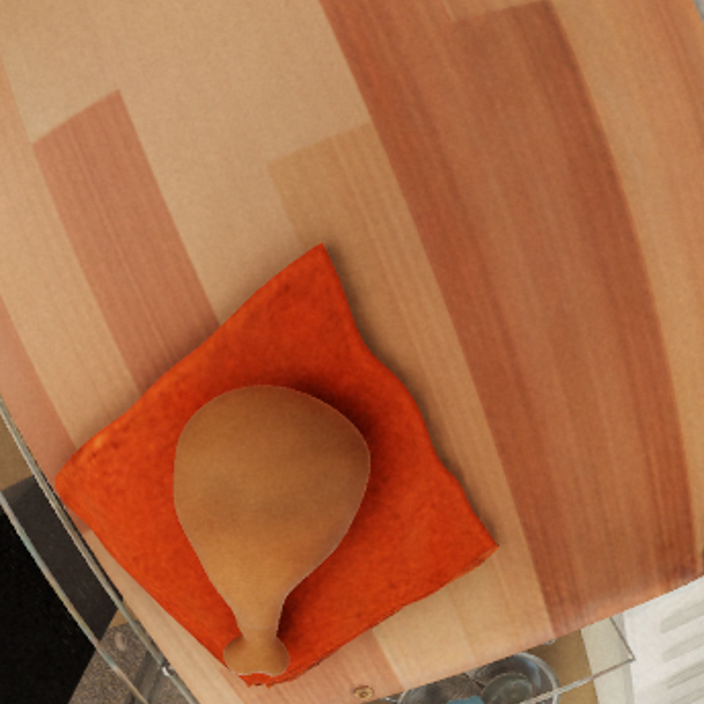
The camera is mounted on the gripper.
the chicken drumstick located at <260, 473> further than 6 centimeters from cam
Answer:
yes
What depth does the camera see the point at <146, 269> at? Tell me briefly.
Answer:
15.3 centimeters or so.
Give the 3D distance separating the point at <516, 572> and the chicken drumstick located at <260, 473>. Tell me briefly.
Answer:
Somewhere around 10.0 centimeters.
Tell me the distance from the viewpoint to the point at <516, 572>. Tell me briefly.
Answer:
It's 17.2 centimeters away.
